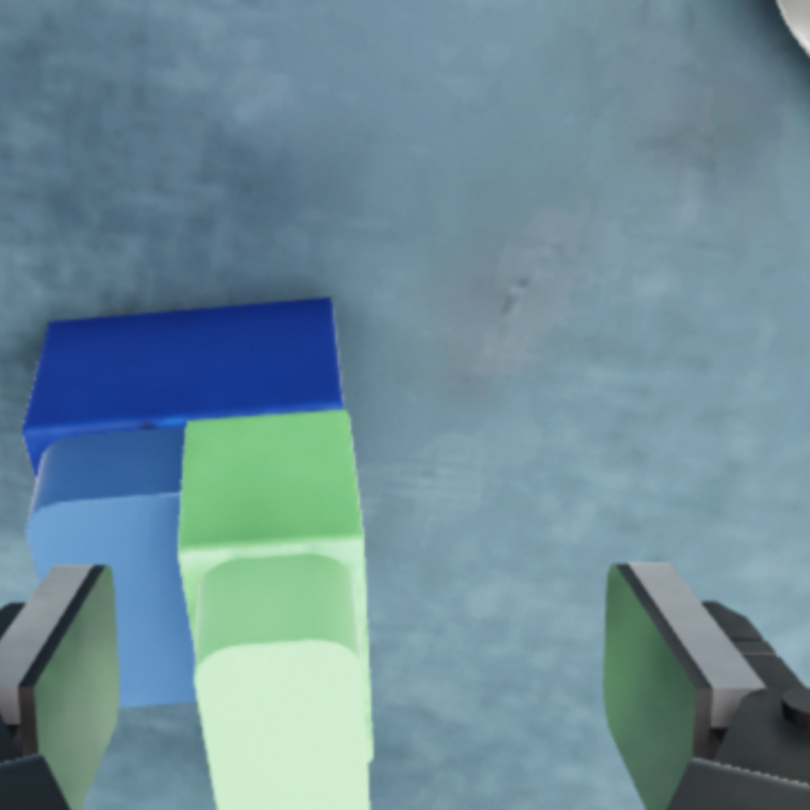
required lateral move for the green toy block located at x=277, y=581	Left
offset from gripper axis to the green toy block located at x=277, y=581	Left 0.013m; down 0.011m
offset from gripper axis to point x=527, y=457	Right 0.043m; down 0.016m
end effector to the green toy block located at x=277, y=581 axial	0.047m
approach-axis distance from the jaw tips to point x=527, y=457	0.145m
